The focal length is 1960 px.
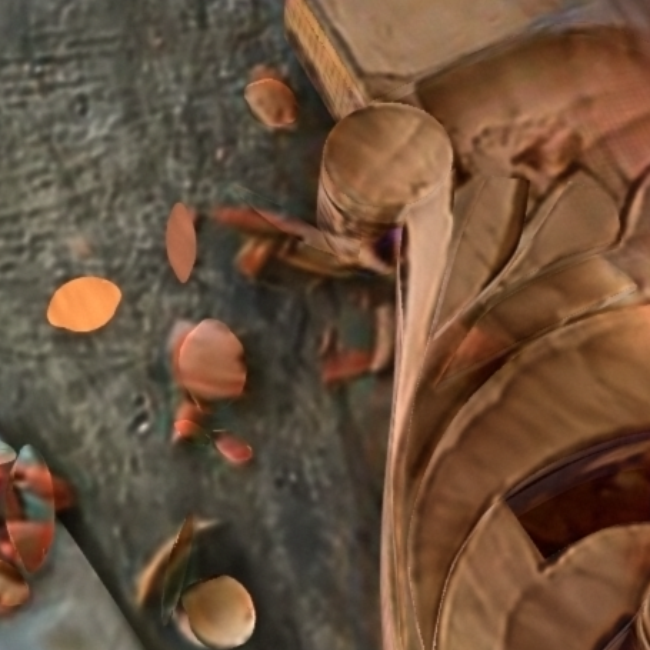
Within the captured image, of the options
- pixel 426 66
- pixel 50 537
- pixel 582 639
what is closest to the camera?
pixel 582 639

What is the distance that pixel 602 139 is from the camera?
0.587 metres

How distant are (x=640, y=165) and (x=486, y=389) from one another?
0.301 feet

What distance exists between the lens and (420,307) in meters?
0.550

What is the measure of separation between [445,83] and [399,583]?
0.162 metres

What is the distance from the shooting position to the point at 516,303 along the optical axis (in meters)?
0.555

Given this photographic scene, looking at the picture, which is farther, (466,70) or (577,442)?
(466,70)

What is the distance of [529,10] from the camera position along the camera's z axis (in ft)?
1.966

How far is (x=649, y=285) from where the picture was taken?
0.565 m

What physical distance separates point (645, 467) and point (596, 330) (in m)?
0.043

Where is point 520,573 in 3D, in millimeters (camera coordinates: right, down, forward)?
(51, 65, 515)

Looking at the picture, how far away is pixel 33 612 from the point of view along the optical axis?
54.0cm

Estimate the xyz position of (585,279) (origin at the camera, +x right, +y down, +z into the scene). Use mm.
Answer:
(74, -13, 559)

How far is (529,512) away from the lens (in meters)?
0.554

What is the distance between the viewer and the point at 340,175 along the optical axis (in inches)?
22.31

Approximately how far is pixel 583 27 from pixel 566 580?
18.0cm
